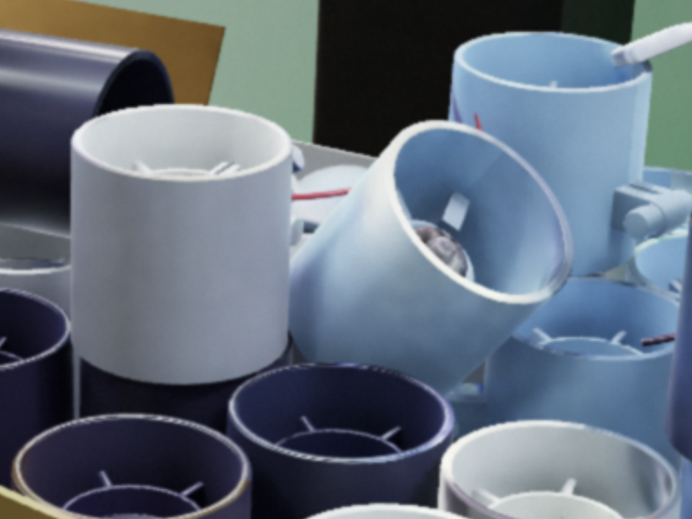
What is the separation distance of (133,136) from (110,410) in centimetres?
7.2

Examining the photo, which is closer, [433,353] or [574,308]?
[433,353]

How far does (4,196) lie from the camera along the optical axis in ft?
2.075

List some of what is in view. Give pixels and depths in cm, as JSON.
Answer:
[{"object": "light blue housing", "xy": [422, 276], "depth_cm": 56.1}]

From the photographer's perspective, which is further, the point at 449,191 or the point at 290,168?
the point at 449,191

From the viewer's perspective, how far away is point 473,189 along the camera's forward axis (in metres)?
0.608

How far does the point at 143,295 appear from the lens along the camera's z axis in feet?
1.830

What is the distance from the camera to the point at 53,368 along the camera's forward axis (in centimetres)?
58.3

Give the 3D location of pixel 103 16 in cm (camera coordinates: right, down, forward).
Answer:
(-19.0, -19.0, 176.7)

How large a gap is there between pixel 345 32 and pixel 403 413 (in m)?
0.822

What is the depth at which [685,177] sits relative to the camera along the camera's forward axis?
72.9cm

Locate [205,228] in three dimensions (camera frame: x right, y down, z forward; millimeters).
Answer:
(-34, -8, 551)

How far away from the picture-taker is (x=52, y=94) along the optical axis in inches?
24.49

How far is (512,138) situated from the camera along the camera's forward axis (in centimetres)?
62.9

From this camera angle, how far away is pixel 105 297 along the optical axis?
563mm

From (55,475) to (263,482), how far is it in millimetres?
50

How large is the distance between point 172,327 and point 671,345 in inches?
5.97
